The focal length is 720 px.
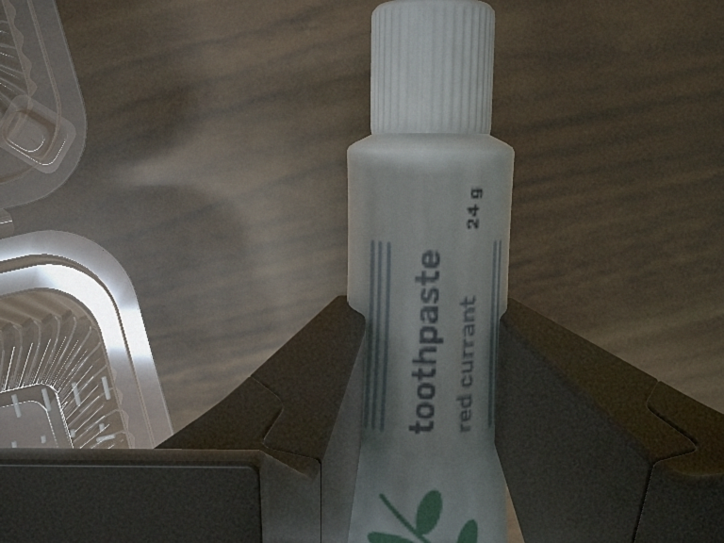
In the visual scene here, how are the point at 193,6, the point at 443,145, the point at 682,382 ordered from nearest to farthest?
the point at 443,145, the point at 193,6, the point at 682,382

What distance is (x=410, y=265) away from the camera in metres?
0.094

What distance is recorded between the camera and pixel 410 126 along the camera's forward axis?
0.094 m

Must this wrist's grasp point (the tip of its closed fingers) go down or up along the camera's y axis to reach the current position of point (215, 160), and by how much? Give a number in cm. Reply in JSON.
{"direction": "up", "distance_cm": 3.6}

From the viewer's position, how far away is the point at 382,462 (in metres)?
0.100

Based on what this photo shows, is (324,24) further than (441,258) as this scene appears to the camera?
Yes

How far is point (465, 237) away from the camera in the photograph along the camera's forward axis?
93mm

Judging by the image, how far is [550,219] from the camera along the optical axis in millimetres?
182

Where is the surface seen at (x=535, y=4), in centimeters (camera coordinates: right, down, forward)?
(4.2, -6.4, 17.2)

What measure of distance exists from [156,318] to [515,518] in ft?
0.365

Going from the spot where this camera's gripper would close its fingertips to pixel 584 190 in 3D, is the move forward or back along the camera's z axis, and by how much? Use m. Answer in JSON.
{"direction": "forward", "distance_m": 0.068}

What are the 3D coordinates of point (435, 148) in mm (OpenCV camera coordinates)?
(9, -16, 91)

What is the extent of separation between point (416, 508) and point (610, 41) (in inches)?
5.02

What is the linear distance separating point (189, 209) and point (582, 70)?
0.103 meters

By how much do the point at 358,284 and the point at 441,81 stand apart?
0.096 feet

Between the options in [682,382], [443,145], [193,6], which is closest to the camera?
[443,145]

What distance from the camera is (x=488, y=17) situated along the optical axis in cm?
9.5

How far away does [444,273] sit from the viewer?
0.093 meters

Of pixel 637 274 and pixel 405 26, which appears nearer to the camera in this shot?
pixel 405 26

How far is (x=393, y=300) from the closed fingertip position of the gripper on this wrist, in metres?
0.019

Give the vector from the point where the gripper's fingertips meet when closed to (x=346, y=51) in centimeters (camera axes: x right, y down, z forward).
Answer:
(-1.2, -6.2, 6.0)

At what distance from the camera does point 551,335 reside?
0.092 m

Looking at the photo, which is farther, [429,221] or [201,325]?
[201,325]

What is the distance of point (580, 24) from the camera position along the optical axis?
6.84 inches

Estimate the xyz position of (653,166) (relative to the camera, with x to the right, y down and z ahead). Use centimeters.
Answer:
(7.4, -2.7, 18.1)

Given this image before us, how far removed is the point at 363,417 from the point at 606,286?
10.8cm

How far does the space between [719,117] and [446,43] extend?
4.63 inches
